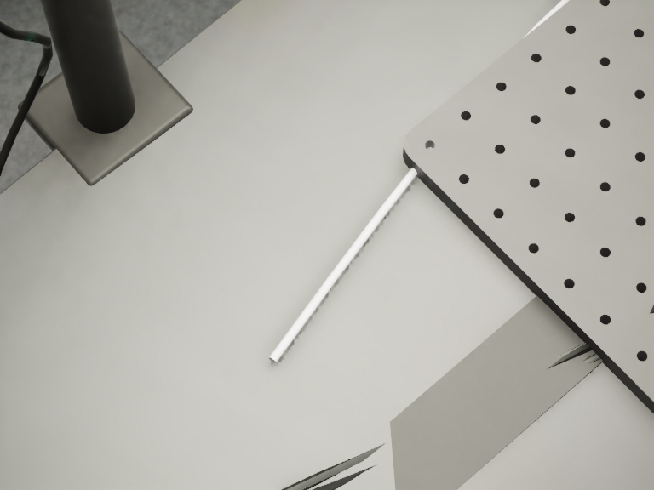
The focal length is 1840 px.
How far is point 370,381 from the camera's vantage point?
908 millimetres

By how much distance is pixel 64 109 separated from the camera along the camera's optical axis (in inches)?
37.84

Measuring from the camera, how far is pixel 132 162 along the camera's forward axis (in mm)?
951

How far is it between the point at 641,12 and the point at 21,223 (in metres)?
0.343

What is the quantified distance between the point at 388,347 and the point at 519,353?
6.5 centimetres

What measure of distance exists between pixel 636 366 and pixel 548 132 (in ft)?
0.433

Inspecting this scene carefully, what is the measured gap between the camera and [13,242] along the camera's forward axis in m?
0.934

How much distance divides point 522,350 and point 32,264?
0.819 feet

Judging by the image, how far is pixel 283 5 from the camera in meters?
0.987

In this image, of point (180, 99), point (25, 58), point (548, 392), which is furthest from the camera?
point (25, 58)

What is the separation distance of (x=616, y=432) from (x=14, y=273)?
31.0 centimetres

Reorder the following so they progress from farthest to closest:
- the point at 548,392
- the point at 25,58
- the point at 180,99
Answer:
the point at 25,58
the point at 180,99
the point at 548,392

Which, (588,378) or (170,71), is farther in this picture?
(170,71)

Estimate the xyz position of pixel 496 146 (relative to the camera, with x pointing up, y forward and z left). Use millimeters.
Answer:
(51, 945, -87)

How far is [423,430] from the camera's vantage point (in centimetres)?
89.8

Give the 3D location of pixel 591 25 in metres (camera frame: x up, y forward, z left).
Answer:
(0.116, 0.970, -0.139)

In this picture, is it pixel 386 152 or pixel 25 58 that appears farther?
pixel 25 58

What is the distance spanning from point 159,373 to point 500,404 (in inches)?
6.63

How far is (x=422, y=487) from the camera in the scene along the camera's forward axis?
0.888m

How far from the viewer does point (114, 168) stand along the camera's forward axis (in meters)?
0.949

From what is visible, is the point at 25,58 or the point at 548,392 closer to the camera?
the point at 548,392

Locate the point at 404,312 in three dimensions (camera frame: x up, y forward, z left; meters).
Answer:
(-0.034, 0.922, -0.039)

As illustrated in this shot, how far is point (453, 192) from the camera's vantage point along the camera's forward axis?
0.933m
